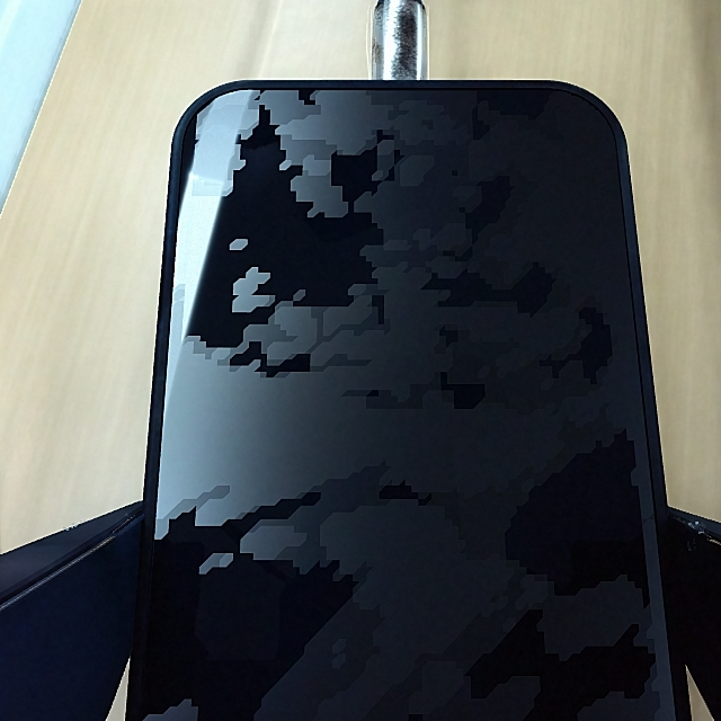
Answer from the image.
Query: Find the distance between the spot at (65, 562) and the camera.
Result: 77 mm.
Query: What is the depth value of the spot at (59, 509)?
Result: 149 mm.
Query: Is the spot at (474, 42) or is the spot at (76, 417) the farther one from the camera?
Result: The spot at (474, 42).
Query: Of the two, the spot at (395, 159) and the spot at (24, 247), which one is farther back?
Result: The spot at (24, 247).
Query: I'd like the distance from the camera to the spot at (127, 340).
Result: 160 mm.
Query: Quick check: how far is the spot at (59, 509) from the spot at (65, 562)?
Result: 81 mm.
